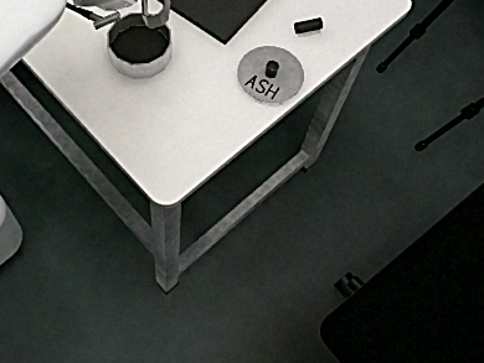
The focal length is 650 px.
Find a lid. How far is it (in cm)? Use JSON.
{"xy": [286, 81], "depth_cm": 106.9}
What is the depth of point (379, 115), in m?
1.869
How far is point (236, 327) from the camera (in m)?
1.589
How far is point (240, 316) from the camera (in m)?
1.601
